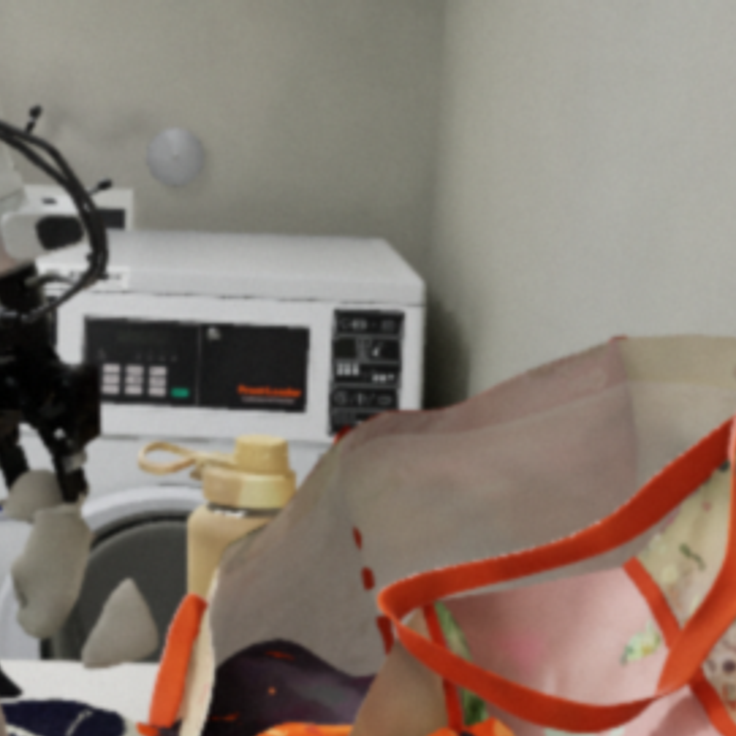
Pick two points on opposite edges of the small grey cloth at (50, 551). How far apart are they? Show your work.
Physical size ≈ 5.6 cm
Endpoints: (13, 559), (89, 544)
Size in pixels = sqrt((89 - 13)^2 + (559 - 544)^2) = 77 px
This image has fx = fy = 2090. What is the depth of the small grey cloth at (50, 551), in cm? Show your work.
Depth = focal length * physical size / size in pixels = 2090 * 5.6 / 77 = 152.0 cm
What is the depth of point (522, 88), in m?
2.868
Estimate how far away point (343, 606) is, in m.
1.296
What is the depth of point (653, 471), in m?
1.285
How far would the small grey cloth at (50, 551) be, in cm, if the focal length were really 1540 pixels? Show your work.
Depth = focal length * physical size / size in pixels = 1540 * 5.6 / 77 = 112.0 cm
